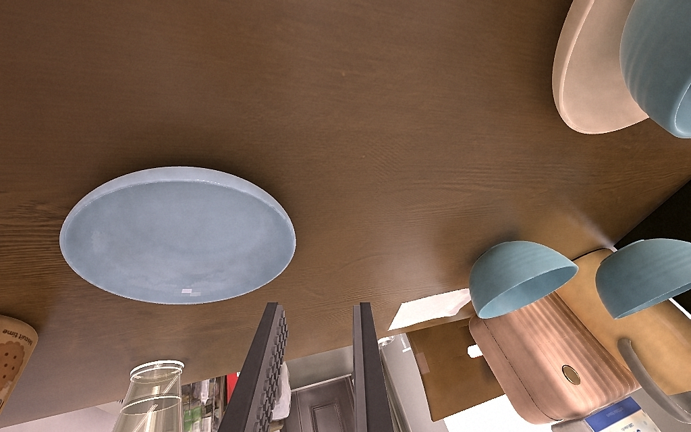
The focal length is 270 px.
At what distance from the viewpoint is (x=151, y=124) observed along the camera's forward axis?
146 mm

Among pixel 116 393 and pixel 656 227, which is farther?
pixel 656 227

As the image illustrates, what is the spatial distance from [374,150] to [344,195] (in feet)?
0.155

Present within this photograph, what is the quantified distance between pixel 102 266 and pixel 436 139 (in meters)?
0.261

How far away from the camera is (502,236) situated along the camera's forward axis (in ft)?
1.236

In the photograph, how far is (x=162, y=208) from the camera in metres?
0.183

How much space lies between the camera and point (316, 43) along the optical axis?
0.460 feet

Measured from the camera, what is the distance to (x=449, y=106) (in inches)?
7.56

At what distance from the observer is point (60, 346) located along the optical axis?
0.898 ft

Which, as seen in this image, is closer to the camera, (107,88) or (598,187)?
(107,88)

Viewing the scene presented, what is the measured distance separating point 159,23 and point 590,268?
28.58 inches

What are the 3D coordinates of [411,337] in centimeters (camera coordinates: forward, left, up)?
(74.5, -18.7, -34.0)

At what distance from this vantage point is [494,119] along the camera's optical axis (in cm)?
21.3

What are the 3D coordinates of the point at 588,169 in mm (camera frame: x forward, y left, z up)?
(309, -283, 55)

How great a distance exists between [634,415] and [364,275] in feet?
1.769

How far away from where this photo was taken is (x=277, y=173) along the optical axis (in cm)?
19.3
